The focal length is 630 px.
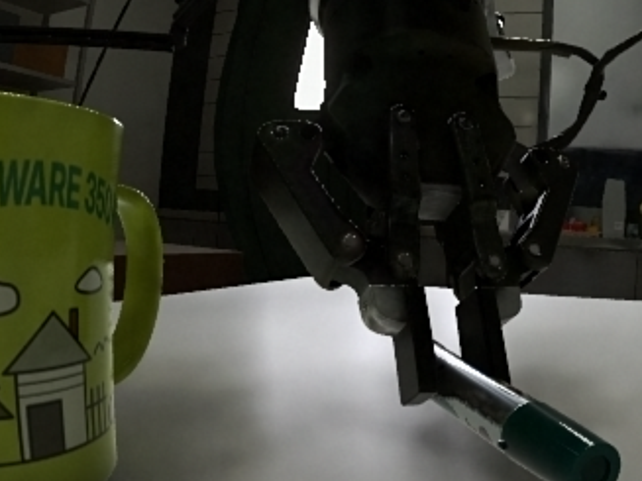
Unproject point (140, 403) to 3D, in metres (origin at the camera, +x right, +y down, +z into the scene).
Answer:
(-0.072, 0.062, 0.234)

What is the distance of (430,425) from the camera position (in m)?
0.224

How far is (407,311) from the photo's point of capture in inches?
8.07

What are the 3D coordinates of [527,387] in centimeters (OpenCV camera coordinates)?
(9.4, 7.0, 27.7)

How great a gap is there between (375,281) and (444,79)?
0.093 meters

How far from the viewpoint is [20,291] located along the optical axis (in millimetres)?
131

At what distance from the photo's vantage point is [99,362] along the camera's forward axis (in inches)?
6.16

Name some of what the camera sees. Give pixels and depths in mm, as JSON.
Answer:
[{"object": "marker", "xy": [470, 383], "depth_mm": 180}]

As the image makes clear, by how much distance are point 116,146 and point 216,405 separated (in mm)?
118

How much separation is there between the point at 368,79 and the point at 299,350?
0.169m

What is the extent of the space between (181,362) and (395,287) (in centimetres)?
14.3

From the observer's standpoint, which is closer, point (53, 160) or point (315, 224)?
point (53, 160)

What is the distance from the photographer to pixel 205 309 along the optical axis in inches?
19.15

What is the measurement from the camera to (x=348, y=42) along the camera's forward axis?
0.240 metres

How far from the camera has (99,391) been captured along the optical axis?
156 millimetres

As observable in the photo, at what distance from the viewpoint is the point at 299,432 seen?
21.3cm
